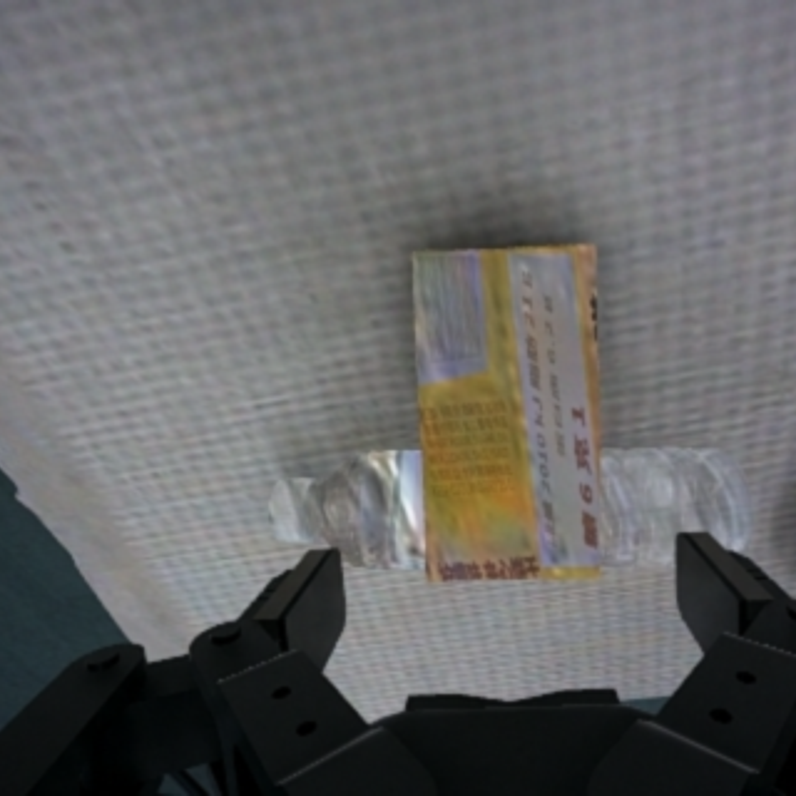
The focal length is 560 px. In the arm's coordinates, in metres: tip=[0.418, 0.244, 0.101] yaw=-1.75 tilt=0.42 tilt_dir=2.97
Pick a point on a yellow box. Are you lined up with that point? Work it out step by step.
Yellow box: at (478, 416)
Going straight down, the gripper lands at: (498, 401)
Error right in the image ≈ -0.008 m
Error up in the image ≈ -0.005 m
Image right, in the arm's axes = (cos(yaw), sin(yaw)) = (cos(-1.75), sin(-1.75)) = (-0.178, -0.984)
Image up, in the arm's axes = (-sin(yaw), cos(yaw)) = (0.984, -0.178)
Move = error right * image right + error up * image up = -0.008 * (-0.178, -0.984) + (-0.005) * (0.984, -0.178) = (-0.003, 0.009) m
Goal = tip + move = (0.418, 0.244) + (-0.003, 0.009) = (0.415, 0.253) m
Length of the move = sqrt((-0.003)^2 + 0.009^2) = 0.009 m
Lined up (within 0.02 m)? 0.009 < 0.02, so yes
